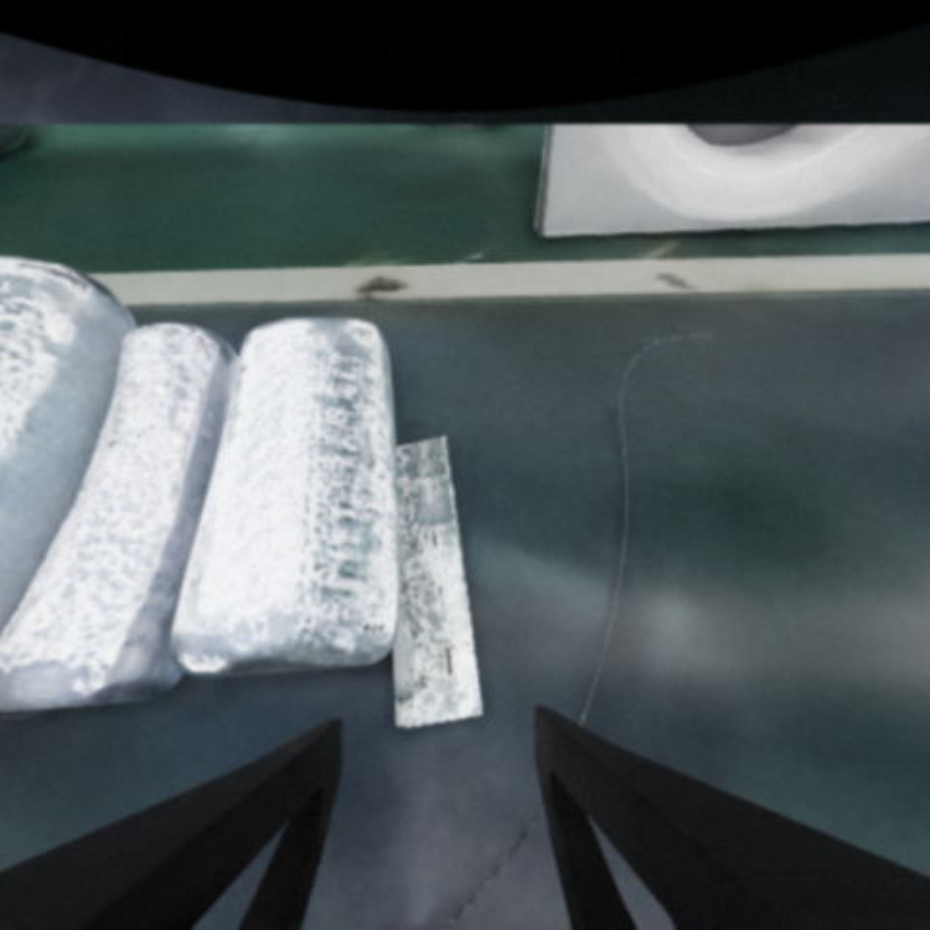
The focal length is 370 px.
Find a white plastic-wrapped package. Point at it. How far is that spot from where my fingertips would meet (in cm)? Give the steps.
Where the fingertips would meet: at (438, 736), depth ≈ 9.7 cm
White plastic-wrapped package: at (322, 496), depth ≈ 15.2 cm
Forward = object depth − fingertip depth = 15.2 − 9.7 = 5.5 cm
Right of the fingertips ≈ -4.9 cm
Down from the fingertips ≈ -5.8 cm
Total distance = √(forward² + right² + down²) = √(5.5² + (-4.9)² + (-5.8)²) = 9.4 cm
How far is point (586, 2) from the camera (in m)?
0.01
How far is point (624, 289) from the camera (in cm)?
25.9
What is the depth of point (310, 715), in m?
0.15
